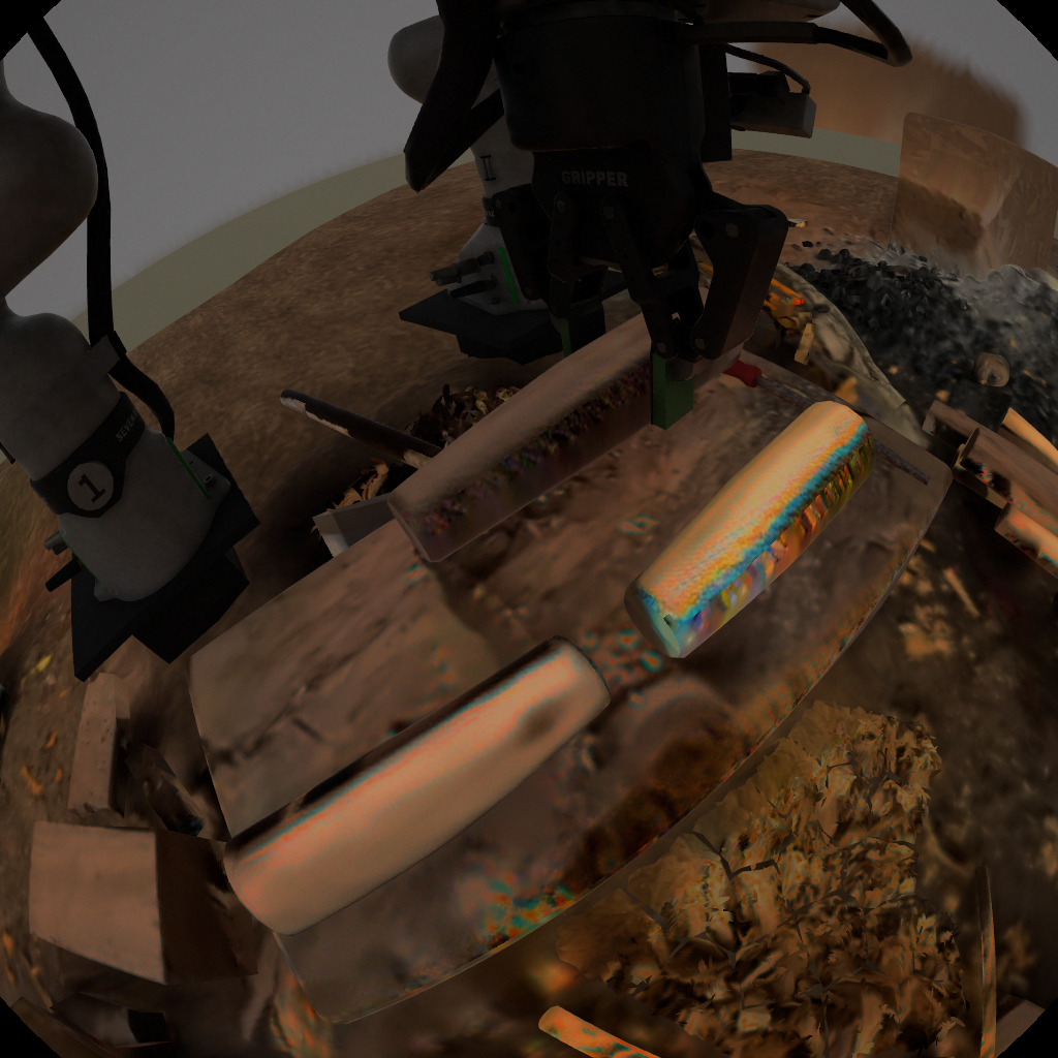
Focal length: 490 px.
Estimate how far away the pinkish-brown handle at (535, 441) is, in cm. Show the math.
Physical size ~ 4.2 cm
Opposite edges: (508, 398), (561, 482)
Apparent size = sqrt((561 - 508)**2 + (482 - 398)**2) = 99 px
Depth = focal length * physical size / apparent size = 490 * 4.2 / 99 = 20.8 cm
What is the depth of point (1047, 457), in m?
0.325
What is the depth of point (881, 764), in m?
0.252
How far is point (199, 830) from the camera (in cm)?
29.9
